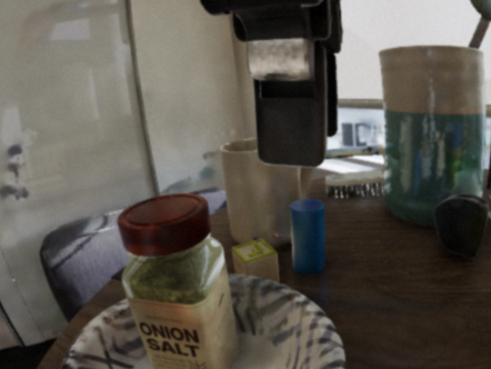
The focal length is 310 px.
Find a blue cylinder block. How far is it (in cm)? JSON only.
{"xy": [311, 232], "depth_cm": 24.3}
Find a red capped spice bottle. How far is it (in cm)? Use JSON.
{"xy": [183, 351], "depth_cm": 13.7}
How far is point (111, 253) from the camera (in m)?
1.204
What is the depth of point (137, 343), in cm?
17.8
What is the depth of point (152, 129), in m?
1.558
